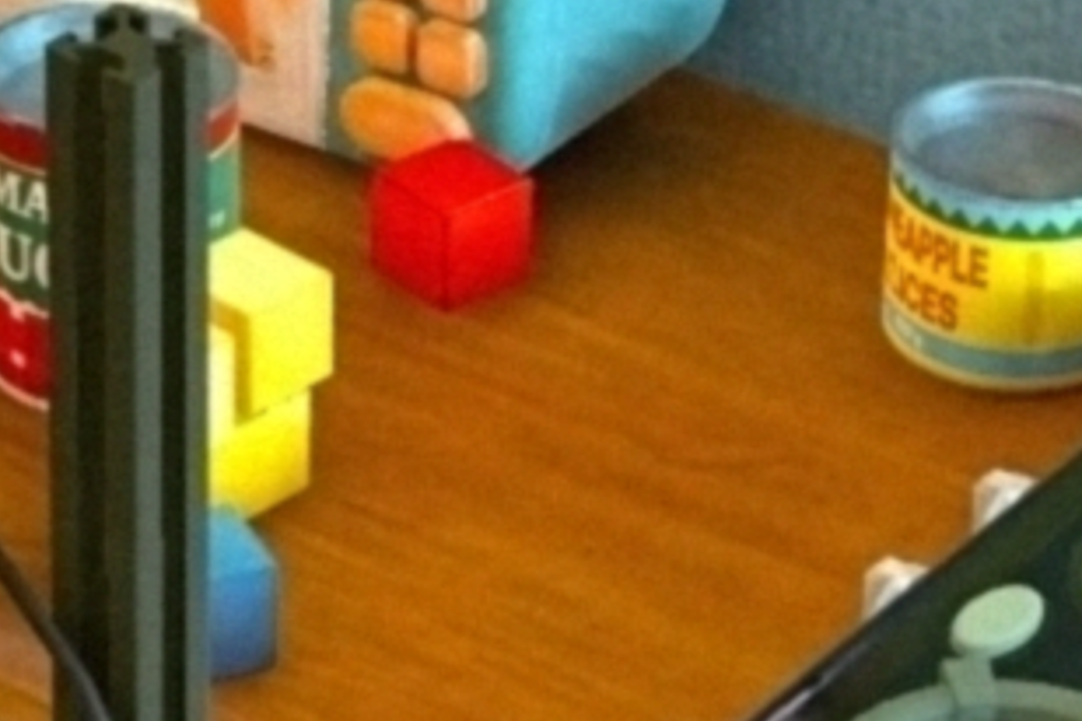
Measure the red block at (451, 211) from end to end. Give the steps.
Real size: about 4.6 cm
Edges: (451, 140), (451, 311)
Size in the image = 311 - 140 = 171 px
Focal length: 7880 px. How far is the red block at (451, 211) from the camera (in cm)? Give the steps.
Distance from the camera = focal length * real size / size in the image = 7880 * 4.6 / 171 = 212.0 cm
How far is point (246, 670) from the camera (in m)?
1.855
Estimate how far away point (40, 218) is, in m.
1.919
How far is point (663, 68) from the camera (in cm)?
206.0
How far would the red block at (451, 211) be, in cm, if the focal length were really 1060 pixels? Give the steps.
Distance from the camera = focal length * real size / size in the image = 1060 * 4.6 / 171 = 28.5 cm
